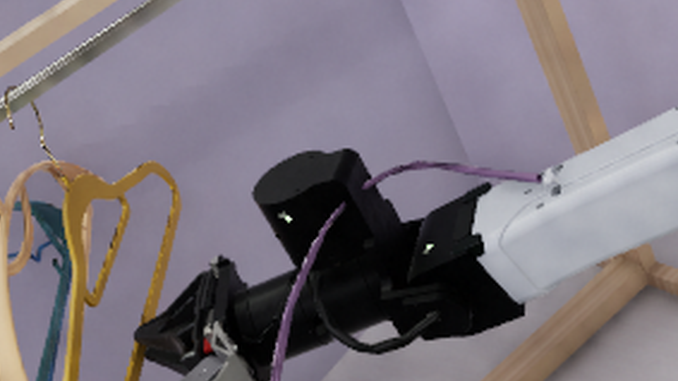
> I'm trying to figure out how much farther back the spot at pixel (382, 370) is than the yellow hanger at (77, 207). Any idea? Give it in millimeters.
437 millimeters
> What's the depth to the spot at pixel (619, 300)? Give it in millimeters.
1054 millimeters
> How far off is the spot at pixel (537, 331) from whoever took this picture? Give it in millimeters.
1043 millimeters
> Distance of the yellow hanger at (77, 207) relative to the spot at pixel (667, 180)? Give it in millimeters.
412 millimeters
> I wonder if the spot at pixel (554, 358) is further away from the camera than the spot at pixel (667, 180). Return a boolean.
True
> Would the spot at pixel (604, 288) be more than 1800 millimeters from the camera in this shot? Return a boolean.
False
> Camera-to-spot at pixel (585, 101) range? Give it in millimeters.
959 millimeters
